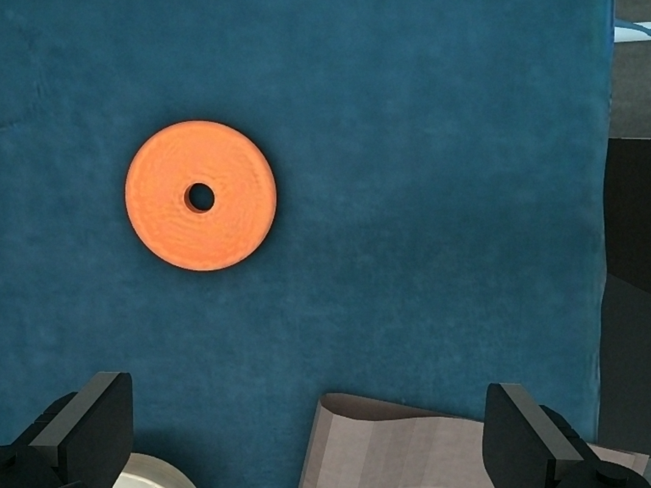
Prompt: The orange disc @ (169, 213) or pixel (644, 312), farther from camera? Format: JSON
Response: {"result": "pixel (644, 312)"}

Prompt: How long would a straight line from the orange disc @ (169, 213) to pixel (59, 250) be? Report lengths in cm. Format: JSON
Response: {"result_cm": 7.6}

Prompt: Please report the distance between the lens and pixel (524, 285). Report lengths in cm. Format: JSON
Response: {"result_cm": 36.0}

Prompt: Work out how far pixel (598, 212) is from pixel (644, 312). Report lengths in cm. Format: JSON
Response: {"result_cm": 70.2}

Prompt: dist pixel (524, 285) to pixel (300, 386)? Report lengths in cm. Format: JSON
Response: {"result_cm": 15.2}

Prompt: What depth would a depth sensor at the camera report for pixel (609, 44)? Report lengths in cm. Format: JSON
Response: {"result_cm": 33.3}

